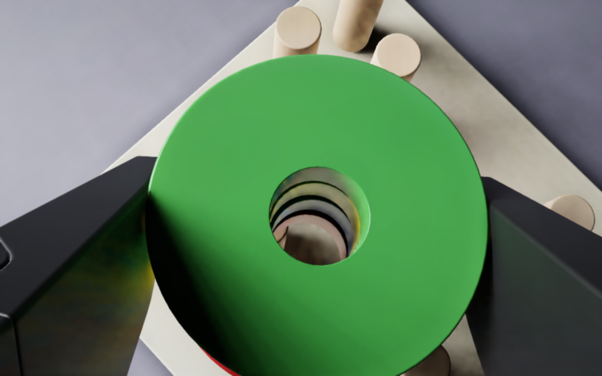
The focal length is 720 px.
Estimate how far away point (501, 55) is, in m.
0.202
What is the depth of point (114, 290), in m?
0.083
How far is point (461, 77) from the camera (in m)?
0.187
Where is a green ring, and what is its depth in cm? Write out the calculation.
Position in the image: (226, 201)
Edges: (145, 215), (488, 215)
Apparent size = 488 - 145 = 343 px
Physical size ~ 4.4 cm
Distance = focal length * physical size / apparent size = 720 * 4.4 / 343 = 9.2 cm
